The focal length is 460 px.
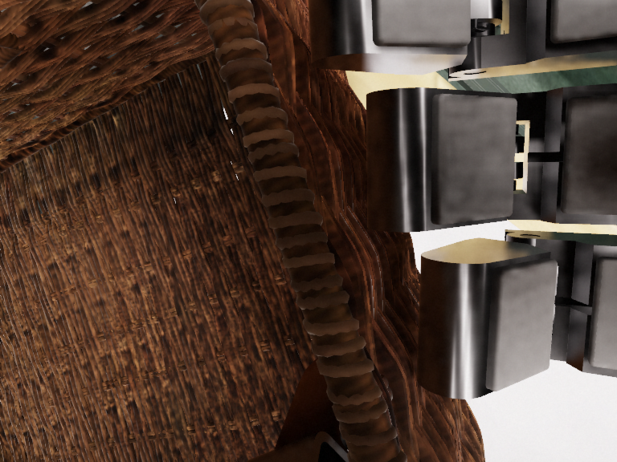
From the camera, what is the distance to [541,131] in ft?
0.364

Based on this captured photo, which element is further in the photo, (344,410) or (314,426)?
(314,426)

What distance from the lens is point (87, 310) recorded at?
0.753ft

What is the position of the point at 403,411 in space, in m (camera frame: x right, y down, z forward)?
(0.019, 0.037, 0.093)

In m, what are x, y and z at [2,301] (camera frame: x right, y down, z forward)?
(-0.166, 0.038, 0.248)

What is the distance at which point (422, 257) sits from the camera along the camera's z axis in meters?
0.099

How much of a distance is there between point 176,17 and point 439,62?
112mm

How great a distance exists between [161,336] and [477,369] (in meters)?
0.164

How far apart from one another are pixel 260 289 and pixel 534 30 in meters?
0.142

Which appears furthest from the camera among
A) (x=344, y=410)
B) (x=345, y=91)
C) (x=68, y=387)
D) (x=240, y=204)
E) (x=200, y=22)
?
(x=68, y=387)

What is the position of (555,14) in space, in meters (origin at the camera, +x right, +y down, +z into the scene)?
(0.047, -0.042, 0.088)

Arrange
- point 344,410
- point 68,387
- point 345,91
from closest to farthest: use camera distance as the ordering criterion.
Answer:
point 344,410 < point 345,91 < point 68,387

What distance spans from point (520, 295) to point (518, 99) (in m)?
0.049

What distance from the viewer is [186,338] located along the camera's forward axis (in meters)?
0.212

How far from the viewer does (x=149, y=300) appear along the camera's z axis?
0.219 meters

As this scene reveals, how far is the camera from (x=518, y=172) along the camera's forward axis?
0.116m

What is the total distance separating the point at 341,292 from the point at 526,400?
461 mm

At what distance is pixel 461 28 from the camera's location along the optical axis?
8.6cm

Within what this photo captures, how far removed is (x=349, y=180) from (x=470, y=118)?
0.032 meters

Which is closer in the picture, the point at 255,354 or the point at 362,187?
the point at 362,187

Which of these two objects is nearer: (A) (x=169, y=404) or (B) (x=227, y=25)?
(B) (x=227, y=25)

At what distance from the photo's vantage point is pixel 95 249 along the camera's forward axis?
226mm

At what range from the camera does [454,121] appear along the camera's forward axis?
0.300ft
